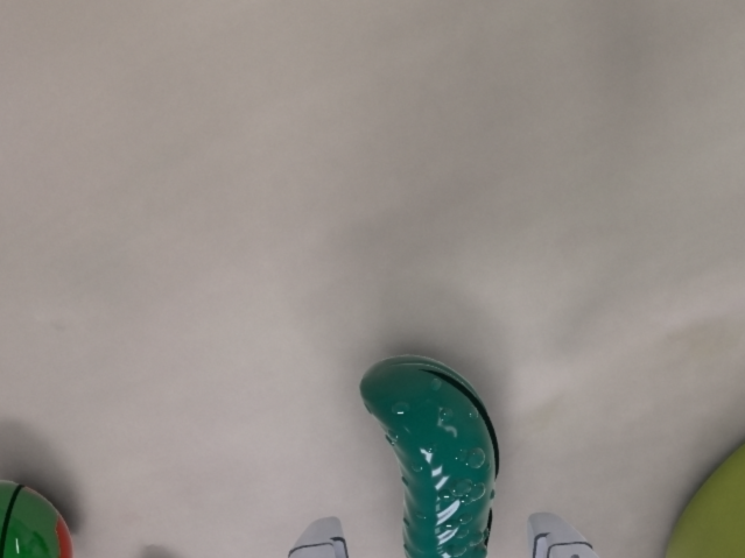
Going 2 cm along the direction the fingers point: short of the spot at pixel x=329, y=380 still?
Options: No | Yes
Yes

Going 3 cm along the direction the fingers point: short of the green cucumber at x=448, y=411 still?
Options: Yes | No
No

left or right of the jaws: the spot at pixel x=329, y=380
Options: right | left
left

